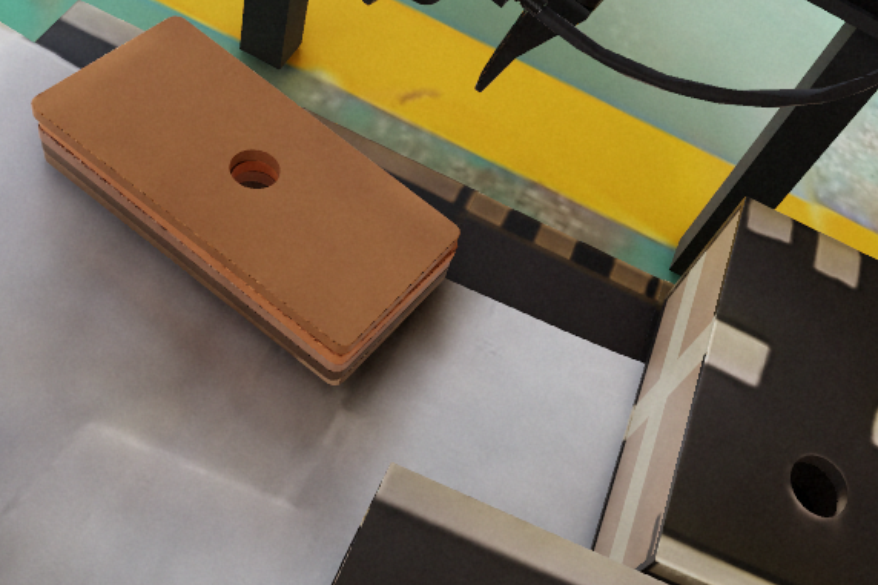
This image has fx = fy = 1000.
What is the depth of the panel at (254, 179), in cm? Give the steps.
Physical span ≈ 20.6 cm
Edge pixels: (99, 58), (405, 296)
Span in pixels = √((405 − 99)² + (296 − 58)²) = 388 px
Distance from the camera = focal length × physical span / span in pixels = 1000 × 20.6 / 388 = 53.1 cm
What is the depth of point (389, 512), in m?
0.382
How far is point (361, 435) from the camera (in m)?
0.514
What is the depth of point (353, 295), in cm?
50.2
